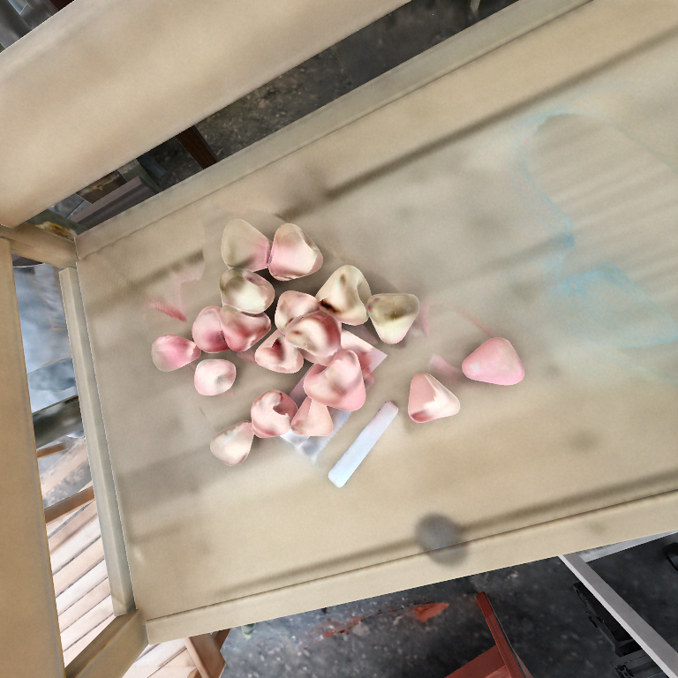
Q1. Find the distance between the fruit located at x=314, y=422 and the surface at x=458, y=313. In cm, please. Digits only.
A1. 13.6

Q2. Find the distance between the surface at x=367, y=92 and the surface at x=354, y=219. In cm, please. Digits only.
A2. 12.2

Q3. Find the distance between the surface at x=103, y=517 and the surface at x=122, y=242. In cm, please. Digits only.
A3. 27.1

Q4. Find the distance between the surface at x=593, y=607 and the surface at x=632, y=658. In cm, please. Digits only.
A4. 13.4

